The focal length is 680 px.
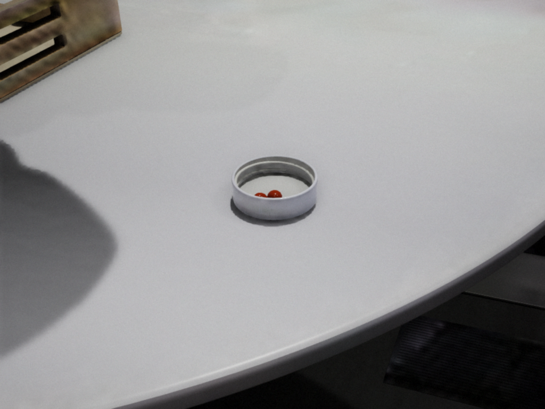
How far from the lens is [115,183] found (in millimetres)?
333

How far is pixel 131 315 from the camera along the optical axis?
0.253 m

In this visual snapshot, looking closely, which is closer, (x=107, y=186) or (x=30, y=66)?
(x=107, y=186)

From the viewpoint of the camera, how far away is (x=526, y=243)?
29.3 cm

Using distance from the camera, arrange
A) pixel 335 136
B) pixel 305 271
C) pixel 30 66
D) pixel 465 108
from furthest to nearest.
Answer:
pixel 30 66 → pixel 465 108 → pixel 335 136 → pixel 305 271

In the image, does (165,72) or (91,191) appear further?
(165,72)

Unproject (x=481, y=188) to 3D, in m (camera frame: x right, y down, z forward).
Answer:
(0.099, -0.008, 0.322)

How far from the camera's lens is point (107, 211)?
313 millimetres

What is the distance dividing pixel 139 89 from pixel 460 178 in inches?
8.27

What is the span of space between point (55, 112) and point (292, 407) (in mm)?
1237

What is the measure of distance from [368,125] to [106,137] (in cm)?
14.6

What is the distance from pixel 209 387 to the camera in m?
0.227

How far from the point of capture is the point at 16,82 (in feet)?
1.391

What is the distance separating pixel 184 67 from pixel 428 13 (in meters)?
0.211

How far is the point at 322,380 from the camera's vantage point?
1577 millimetres

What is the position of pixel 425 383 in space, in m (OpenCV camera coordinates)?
(0.351, 0.411, 1.553)

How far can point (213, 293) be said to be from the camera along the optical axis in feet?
0.863
